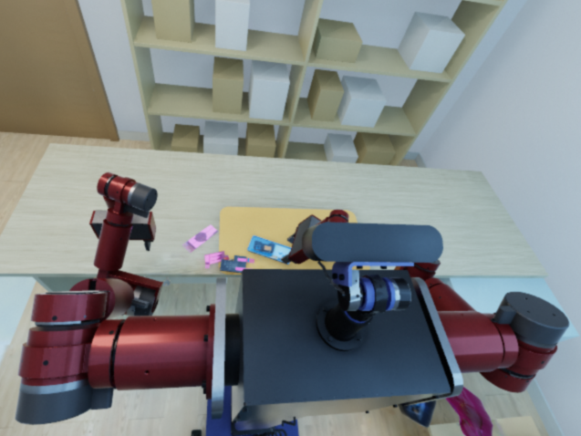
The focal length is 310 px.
The scene depth at point x=191, y=240 is 1111mm.
Looking through the camera, the pink adhesive sheet at x=197, y=240 is about 1115mm away.
The photo places the pink plastic bag at x=476, y=431 at a depth of 1126mm.
From where the picture was taken, the blue phone back cover at x=276, y=256 is about 1139mm away.
Comparing the black phone battery at x=238, y=259 and point x=359, y=343, the more distant object is the black phone battery at x=238, y=259.
The depth of point x=518, y=375 is 614mm.
Point x=36, y=387 appears at a camera distance of 399mm.
